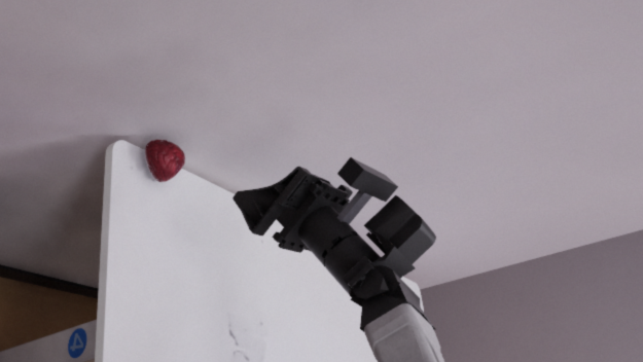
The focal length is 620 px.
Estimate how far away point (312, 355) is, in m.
1.300
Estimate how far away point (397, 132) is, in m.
1.135
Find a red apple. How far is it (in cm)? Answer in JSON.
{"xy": [159, 152], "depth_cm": 102.8}
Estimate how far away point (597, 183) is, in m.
1.419
